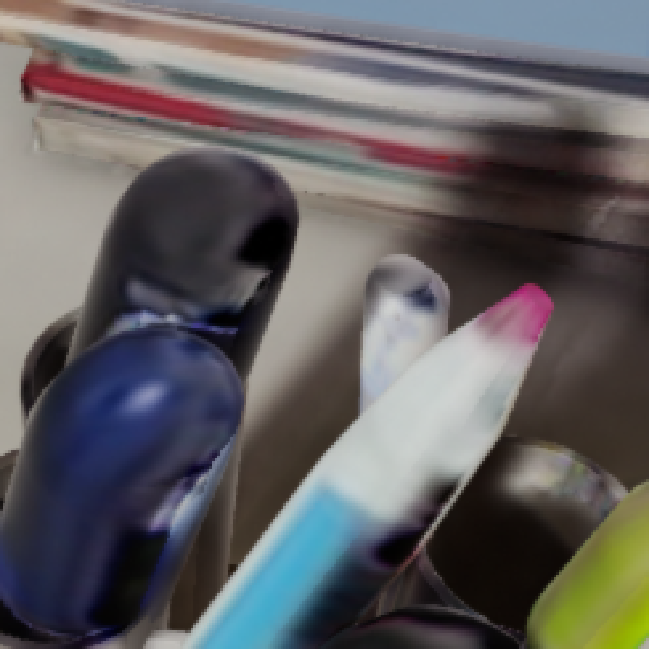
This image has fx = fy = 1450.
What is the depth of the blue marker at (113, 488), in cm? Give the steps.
Real size ≈ 2.0 cm
Edges: (16, 460), (206, 515)
Size in the image = √((206 - 16)² + (515 - 460)²) = 198 px
Distance from the camera = focal length · real size / size in the image = 1450 · 2.0 / 198 = 14.6 cm
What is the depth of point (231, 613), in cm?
14.5
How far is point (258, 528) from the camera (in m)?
0.293
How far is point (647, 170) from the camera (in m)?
0.329
